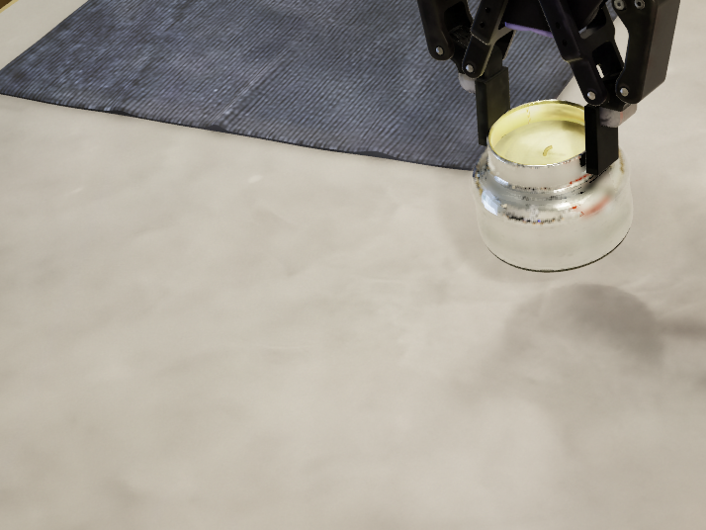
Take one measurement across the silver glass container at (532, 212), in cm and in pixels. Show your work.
Physical size ≈ 9.1 cm
Edges: (547, 100), (553, 272)
Size in the image = sqrt((553 - 547)^2 + (272 - 100)^2) = 172 px
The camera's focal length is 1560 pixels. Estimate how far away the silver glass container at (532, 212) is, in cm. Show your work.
Depth = focal length * physical size / size in the image = 1560 * 9.1 / 172 = 82.5 cm
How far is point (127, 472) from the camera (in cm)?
79.6
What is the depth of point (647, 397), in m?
0.785
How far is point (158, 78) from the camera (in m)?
1.112
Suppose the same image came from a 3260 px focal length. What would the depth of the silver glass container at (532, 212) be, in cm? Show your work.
Depth = focal length * physical size / size in the image = 3260 * 9.1 / 172 = 172.5 cm
